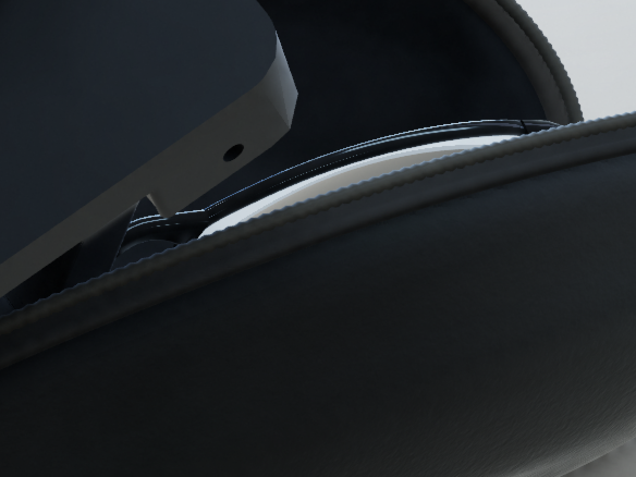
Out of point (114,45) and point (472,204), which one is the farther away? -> point (472,204)
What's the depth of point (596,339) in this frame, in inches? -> 14.4
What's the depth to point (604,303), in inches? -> 14.3
